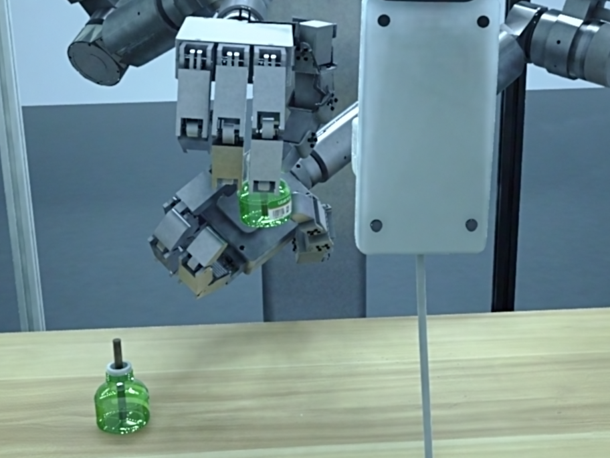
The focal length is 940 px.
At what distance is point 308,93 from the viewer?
2.733 feet

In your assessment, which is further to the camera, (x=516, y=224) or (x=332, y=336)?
(x=516, y=224)

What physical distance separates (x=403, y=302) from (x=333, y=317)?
1506 mm

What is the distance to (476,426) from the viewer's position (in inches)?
31.32

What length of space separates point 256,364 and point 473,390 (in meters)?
0.21

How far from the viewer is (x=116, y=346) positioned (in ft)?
2.59

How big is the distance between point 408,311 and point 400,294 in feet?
0.42

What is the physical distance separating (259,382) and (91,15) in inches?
22.42

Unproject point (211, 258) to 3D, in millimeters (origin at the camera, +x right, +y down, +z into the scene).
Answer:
(-81, 25, 826)

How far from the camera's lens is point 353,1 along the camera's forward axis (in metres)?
1.13

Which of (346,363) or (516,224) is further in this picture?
(516,224)

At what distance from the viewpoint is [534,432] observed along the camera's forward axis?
0.79 meters

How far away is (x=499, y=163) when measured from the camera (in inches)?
73.91

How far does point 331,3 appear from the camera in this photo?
3.717 ft

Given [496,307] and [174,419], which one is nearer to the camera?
[174,419]

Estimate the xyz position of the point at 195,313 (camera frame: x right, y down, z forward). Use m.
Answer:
(-0.312, 0.241, 2.707)

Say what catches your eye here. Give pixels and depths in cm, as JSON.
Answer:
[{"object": "power strip cable", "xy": [425, 412], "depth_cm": 70.3}, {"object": "white power strip", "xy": [412, 56], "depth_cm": 61.4}, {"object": "green liquid bottle", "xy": [124, 411], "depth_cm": 78.8}]

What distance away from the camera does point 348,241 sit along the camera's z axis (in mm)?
1234
